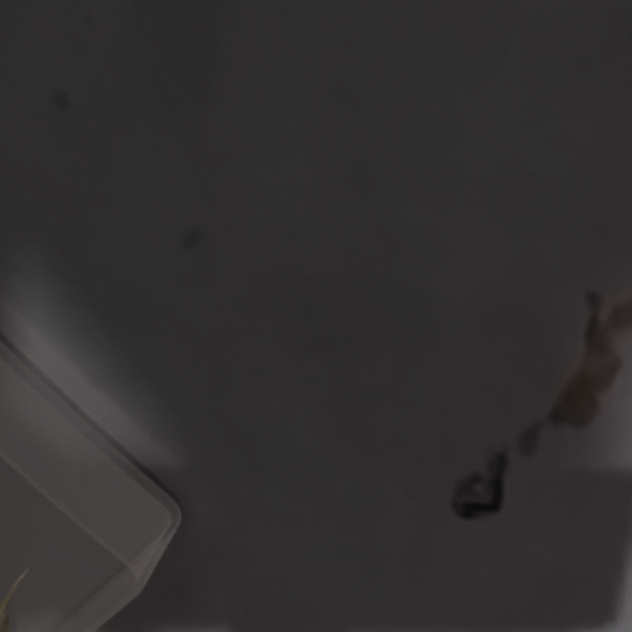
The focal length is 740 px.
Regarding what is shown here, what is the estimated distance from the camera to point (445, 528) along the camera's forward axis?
0.159 meters

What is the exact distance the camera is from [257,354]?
15.0cm

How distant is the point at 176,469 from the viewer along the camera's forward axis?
16.4 cm

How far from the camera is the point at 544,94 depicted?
0.404ft

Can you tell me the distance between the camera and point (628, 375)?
0.139m

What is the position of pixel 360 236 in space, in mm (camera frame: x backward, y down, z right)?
(-138, -15, 8)

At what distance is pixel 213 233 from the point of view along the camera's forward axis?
5.60 inches

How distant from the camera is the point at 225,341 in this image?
150 mm

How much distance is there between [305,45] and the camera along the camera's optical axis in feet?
0.416

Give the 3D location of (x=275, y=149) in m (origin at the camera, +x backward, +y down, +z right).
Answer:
(-0.135, -0.030, -0.008)

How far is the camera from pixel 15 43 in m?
0.134

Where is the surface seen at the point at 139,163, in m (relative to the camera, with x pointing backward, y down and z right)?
(-0.139, -0.029, -0.034)

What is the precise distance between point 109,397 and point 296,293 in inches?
1.96
